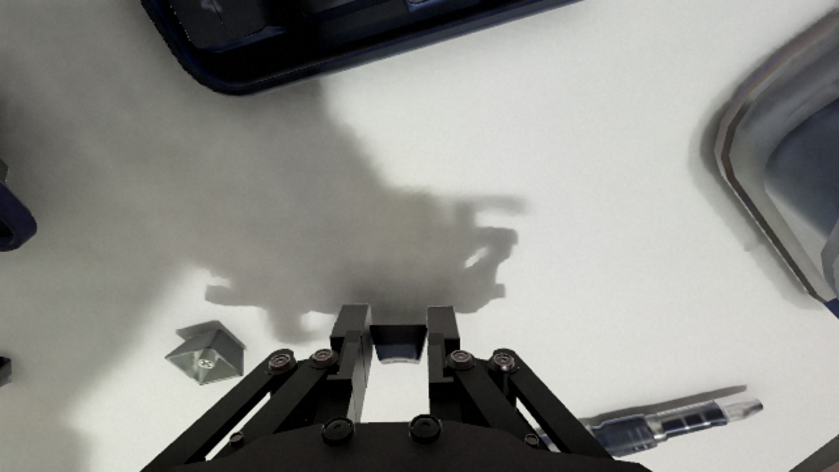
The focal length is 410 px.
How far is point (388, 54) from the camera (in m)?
0.072
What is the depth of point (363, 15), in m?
0.077
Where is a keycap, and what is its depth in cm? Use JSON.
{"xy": [391, 350], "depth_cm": 12.1}
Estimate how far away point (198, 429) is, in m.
0.079
